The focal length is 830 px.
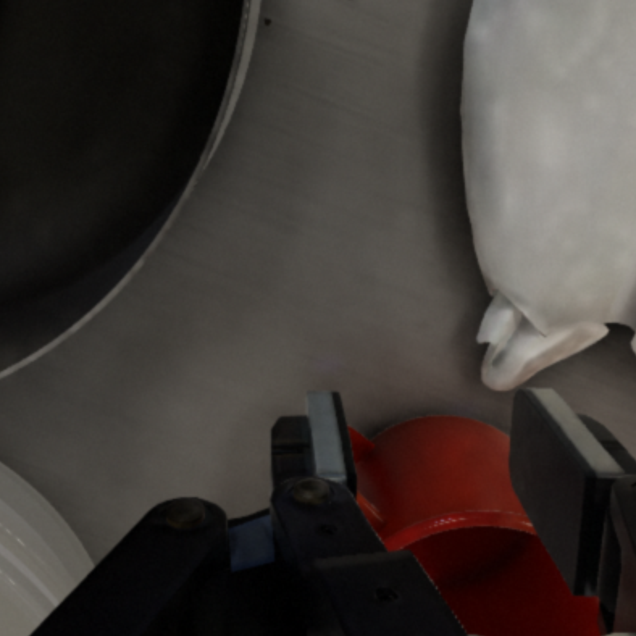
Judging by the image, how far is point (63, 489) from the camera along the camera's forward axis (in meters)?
0.34

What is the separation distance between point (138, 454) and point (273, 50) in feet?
0.55

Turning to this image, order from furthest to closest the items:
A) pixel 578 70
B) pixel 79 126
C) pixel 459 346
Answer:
1. pixel 459 346
2. pixel 79 126
3. pixel 578 70

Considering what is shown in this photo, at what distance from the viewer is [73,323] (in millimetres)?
207

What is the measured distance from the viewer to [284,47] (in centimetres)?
28.4

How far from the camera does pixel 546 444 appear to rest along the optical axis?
5.95 inches

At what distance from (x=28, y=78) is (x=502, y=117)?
16.2cm

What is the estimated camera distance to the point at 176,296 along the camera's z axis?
1.030ft

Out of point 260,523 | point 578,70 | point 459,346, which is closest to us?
point 260,523

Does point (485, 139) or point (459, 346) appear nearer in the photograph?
point (485, 139)

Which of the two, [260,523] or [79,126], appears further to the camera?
[79,126]

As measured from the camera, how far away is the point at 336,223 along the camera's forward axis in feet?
1.00

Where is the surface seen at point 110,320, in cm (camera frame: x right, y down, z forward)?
(-8.0, 0.1, 31.6)

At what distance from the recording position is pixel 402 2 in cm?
28.1

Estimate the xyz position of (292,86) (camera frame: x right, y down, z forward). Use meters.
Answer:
(-0.009, -0.081, 0.289)

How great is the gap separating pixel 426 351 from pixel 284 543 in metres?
0.21

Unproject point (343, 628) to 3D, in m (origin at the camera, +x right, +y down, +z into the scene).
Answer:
(0.002, 0.033, 0.090)

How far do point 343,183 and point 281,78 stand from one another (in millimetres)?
43

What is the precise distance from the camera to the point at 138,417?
1.085 feet

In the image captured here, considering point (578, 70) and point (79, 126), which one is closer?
point (578, 70)

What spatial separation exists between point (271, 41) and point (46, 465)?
19.1cm

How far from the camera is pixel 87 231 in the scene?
290 millimetres

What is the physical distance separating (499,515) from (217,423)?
0.12m
